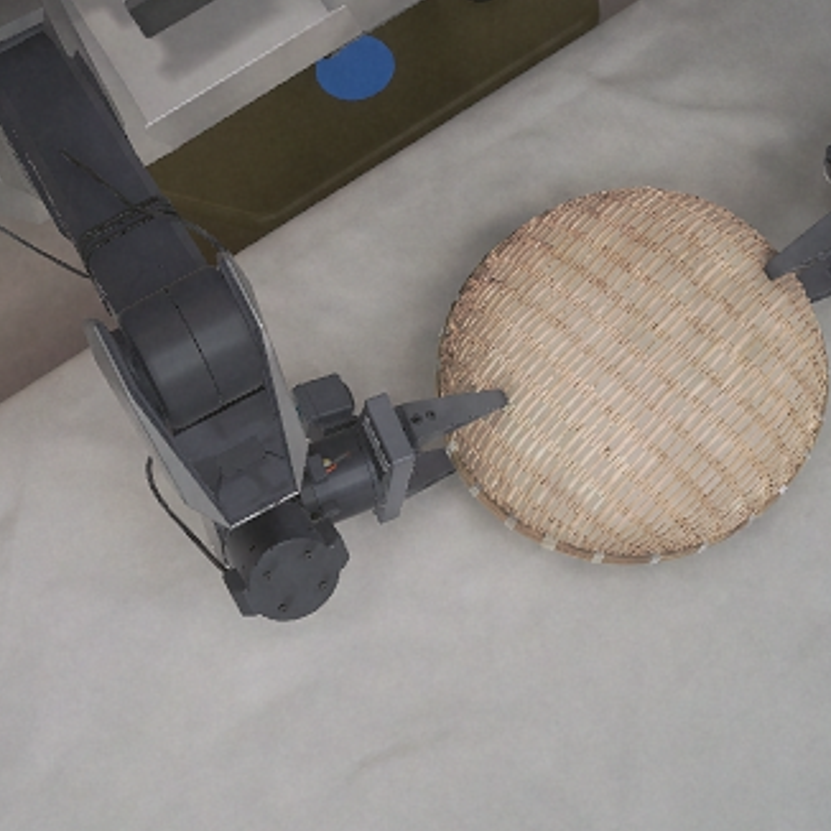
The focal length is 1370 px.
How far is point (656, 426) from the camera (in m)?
0.886
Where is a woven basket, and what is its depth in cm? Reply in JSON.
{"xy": [686, 355], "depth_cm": 90.1}
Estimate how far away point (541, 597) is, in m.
0.956
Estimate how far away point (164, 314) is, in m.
0.653
